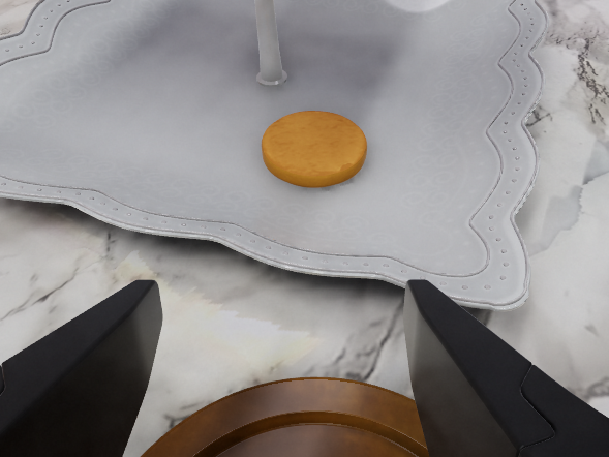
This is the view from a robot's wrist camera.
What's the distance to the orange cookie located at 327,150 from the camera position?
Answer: approximately 21.7 cm
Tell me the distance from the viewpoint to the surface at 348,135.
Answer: approximately 22.3 cm
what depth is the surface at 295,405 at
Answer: approximately 14.6 cm
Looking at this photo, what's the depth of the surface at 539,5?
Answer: approximately 26.9 cm
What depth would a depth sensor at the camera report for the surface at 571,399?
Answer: approximately 6.9 cm
